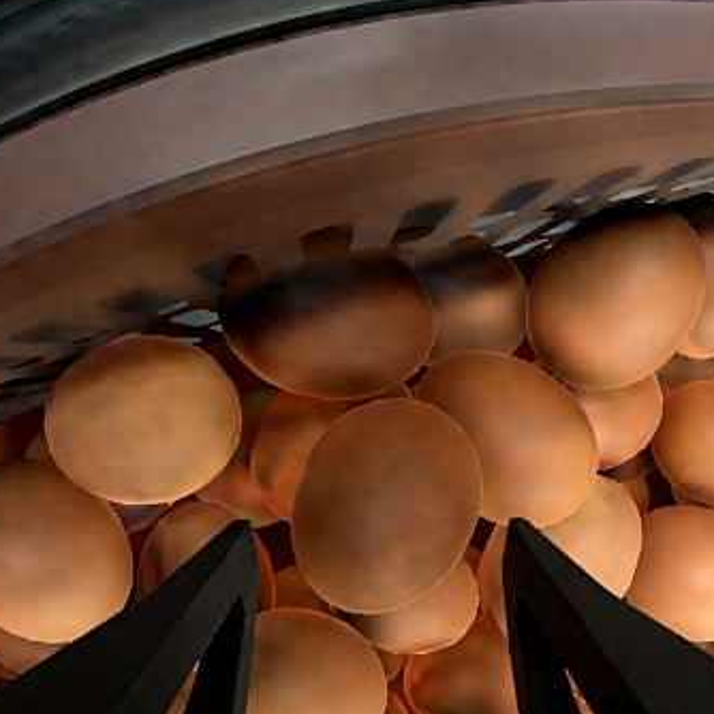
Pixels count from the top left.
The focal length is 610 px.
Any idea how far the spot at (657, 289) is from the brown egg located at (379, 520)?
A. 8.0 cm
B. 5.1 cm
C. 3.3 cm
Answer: A
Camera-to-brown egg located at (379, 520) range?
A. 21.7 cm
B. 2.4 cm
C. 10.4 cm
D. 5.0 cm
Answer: C
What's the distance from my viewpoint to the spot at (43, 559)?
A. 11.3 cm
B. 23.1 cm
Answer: A
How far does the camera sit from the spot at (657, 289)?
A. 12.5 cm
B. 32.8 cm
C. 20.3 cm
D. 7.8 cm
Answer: A
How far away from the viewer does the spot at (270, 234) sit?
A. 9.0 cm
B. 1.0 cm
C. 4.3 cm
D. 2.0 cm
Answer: A
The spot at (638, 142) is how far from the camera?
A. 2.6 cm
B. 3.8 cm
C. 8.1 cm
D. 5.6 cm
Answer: C
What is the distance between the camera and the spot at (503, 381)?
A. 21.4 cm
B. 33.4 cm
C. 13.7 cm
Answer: C
